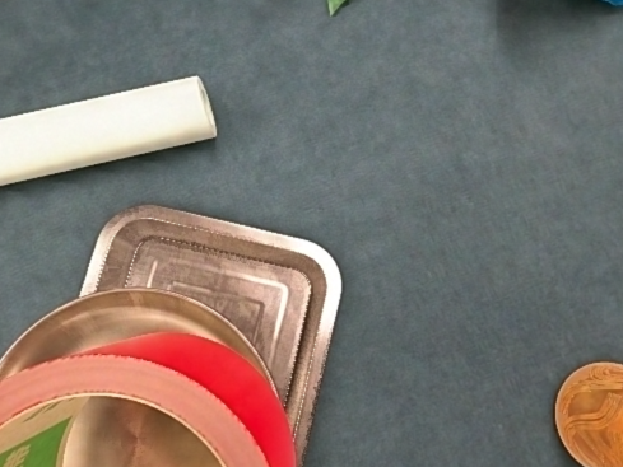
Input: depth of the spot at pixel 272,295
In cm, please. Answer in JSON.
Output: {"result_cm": 24.0}
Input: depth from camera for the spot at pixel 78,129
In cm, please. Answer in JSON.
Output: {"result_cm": 22.0}
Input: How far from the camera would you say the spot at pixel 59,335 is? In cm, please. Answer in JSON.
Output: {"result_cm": 13.8}
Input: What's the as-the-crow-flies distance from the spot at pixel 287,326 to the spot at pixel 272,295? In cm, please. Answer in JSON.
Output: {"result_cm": 2.7}
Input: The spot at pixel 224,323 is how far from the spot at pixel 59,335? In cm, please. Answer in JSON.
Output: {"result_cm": 8.1}
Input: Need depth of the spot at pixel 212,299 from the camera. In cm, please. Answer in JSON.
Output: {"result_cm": 23.8}
